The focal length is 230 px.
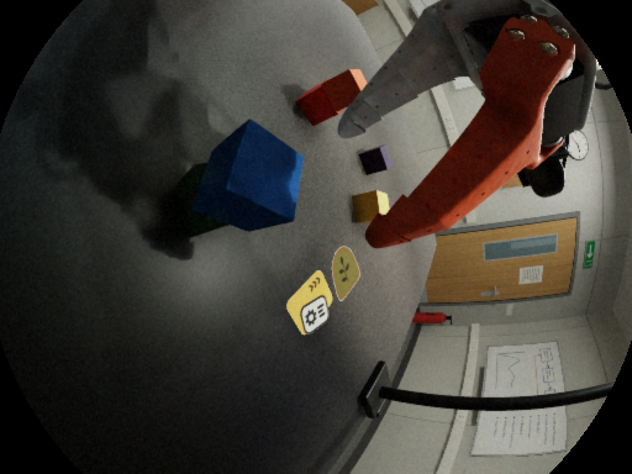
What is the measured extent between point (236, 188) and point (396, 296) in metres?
0.305

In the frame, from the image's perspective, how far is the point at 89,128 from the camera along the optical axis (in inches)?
2.45

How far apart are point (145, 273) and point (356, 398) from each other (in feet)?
0.781

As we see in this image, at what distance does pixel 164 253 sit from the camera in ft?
0.310

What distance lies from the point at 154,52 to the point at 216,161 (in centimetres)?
10.7

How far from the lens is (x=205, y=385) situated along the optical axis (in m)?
0.097

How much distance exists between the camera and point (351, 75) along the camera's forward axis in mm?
150

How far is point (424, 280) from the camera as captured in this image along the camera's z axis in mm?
453

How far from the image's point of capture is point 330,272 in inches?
7.67

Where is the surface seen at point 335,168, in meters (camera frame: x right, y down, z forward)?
(0.019, -0.068, 0.221)

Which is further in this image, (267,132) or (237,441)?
(237,441)

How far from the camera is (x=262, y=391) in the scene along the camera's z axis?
12.4cm

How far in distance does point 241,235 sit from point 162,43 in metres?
0.144

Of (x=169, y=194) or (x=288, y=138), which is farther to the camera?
(x=288, y=138)

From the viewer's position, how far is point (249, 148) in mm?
70

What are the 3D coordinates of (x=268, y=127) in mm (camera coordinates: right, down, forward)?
(-36, -82, 156)
